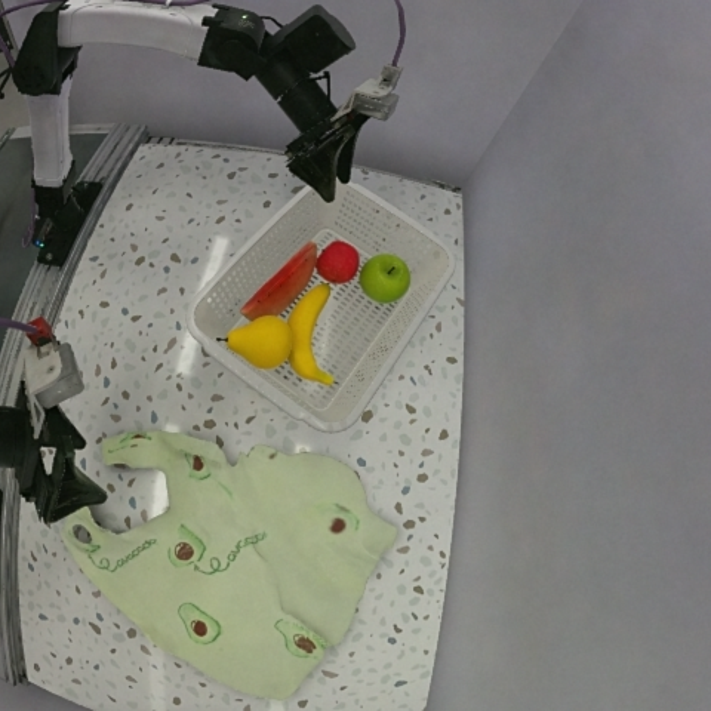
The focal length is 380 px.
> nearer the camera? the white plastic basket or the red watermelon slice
white plastic basket
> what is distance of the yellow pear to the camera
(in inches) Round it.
19
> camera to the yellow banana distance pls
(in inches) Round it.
22
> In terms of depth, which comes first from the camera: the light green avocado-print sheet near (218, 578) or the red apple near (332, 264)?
light green avocado-print sheet
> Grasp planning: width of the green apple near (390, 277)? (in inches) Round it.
3
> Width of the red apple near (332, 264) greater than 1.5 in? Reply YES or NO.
YES.
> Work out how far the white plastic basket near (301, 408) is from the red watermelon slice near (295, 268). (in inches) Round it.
8
